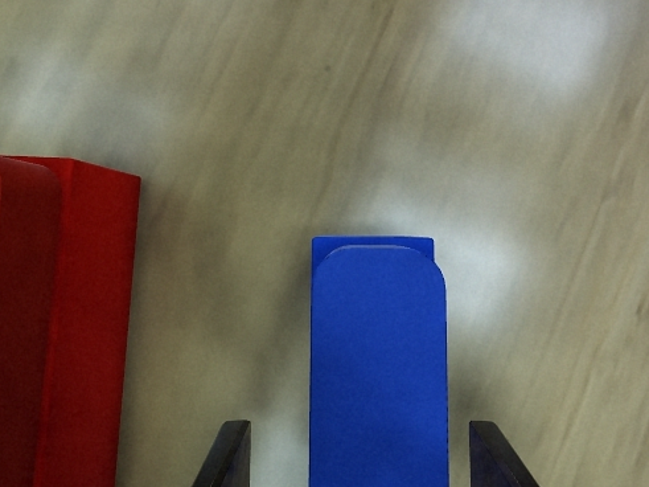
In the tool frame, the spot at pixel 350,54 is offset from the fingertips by 0 cm to the left, 12 cm up and 2 cm forward.
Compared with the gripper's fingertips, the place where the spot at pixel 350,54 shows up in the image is higher.
